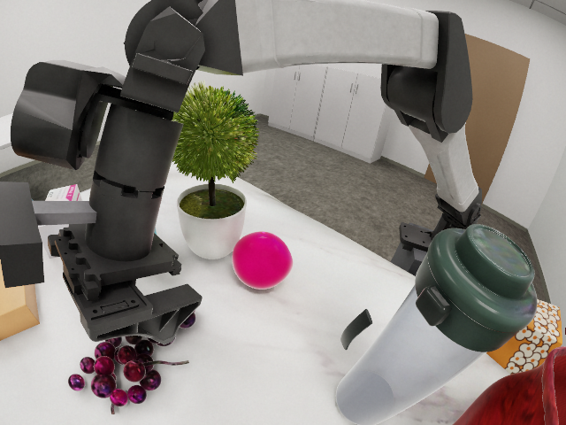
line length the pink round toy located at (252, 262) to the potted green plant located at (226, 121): 0.157 meters
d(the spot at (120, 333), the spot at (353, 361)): 0.237 meters
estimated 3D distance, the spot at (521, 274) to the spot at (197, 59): 0.198 meters
